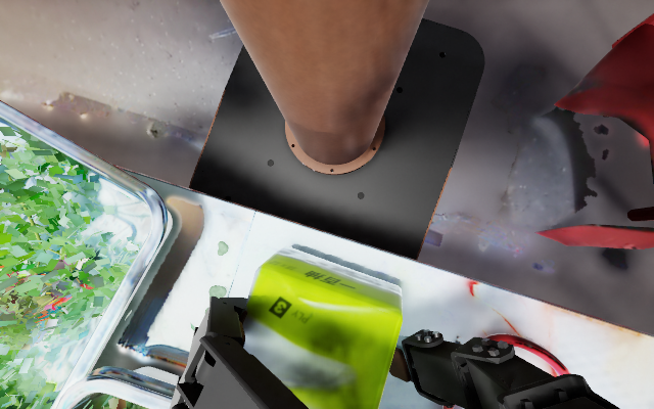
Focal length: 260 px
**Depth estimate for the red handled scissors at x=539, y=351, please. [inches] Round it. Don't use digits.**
eight inches

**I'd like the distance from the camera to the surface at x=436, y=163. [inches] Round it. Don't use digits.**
nineteen inches

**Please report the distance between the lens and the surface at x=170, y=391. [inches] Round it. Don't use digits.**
seven inches

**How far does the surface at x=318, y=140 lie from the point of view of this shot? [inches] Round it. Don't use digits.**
thirteen inches

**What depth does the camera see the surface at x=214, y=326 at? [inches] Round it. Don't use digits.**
five inches

